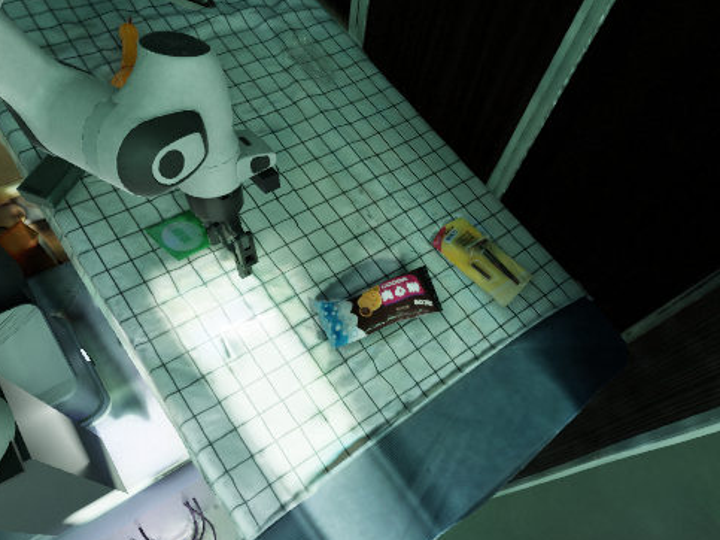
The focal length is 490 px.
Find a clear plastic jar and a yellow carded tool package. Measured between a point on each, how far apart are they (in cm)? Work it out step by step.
Clear plastic jar: at (310, 58), depth: about 101.2 cm
Yellow carded tool package: at (486, 254), depth: about 90.6 cm
Difference in the image plane: about 54.1 cm
Depth difference = 101.2 - 90.6 = 10.6 cm
Straight-line distance = sqrt(difference in the image plane^2 + depth difference^2) = sqrt(54.1^2 + 10.6^2) = 55.1 cm
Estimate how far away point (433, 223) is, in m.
0.94
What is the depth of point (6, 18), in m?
0.43
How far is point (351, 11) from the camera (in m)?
1.15
